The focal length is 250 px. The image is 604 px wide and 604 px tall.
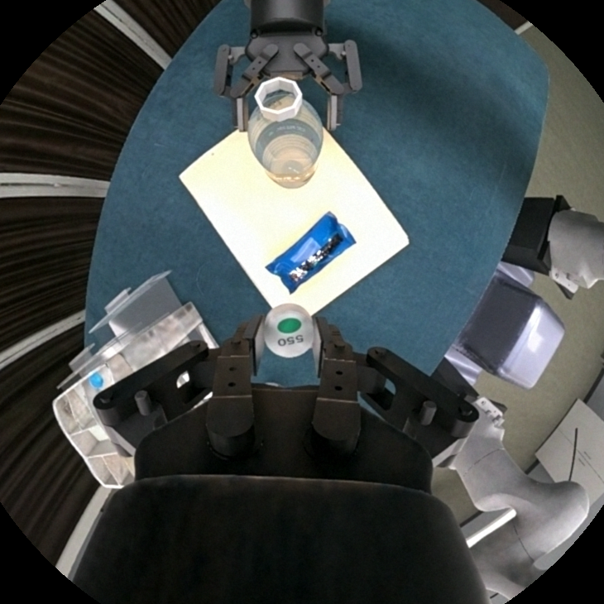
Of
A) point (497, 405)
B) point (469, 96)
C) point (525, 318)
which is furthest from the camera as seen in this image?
point (497, 405)

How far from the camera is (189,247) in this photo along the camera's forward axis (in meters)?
0.357

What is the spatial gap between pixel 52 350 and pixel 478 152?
121.8 cm

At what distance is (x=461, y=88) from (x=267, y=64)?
1.185ft

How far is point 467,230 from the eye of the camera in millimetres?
343

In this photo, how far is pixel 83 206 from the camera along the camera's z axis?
19.05 inches

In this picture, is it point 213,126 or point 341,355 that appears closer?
point 341,355

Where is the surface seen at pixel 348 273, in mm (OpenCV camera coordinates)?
(69, -42, 364)

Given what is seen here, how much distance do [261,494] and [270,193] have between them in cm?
35.5

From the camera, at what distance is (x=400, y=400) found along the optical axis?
88 millimetres

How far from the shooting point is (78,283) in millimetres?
610

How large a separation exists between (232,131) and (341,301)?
31.3cm

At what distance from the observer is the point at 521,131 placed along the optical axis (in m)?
0.271

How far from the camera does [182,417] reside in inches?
2.48

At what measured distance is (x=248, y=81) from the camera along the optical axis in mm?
173

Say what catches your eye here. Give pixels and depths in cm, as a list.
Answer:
- blue packet [315,246]: 32.9 cm
- clear plastic bottle [295,126]: 13.7 cm

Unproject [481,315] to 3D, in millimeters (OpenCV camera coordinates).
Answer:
(460, 34, 522)

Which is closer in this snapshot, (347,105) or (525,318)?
(347,105)
